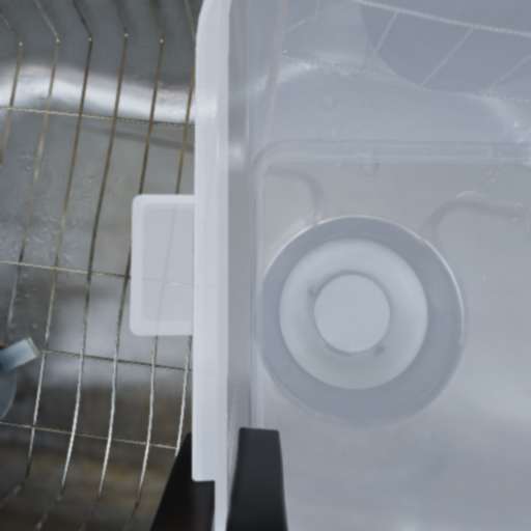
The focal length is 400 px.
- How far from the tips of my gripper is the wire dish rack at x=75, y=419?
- About 24.3 cm.
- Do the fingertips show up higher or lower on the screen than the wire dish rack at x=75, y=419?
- Lower.
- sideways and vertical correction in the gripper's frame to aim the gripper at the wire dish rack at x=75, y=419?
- 12.2 cm to the left and 8.0 cm down.
